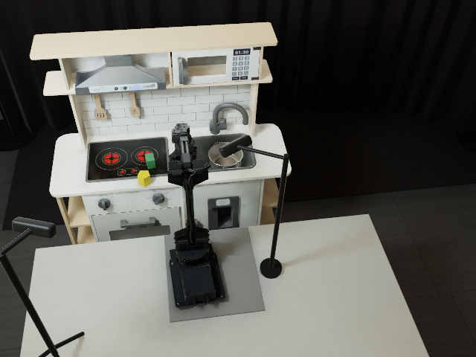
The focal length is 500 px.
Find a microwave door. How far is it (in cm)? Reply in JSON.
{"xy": [190, 65], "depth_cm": 154.9}
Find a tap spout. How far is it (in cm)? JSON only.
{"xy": [241, 108], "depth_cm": 173.3}
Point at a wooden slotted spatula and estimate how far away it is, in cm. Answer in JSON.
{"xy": [98, 103], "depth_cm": 168.0}
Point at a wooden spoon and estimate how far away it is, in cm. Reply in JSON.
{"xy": [134, 110], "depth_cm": 172.6}
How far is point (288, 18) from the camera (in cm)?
244.9
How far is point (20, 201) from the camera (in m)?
2.295
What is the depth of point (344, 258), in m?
1.622
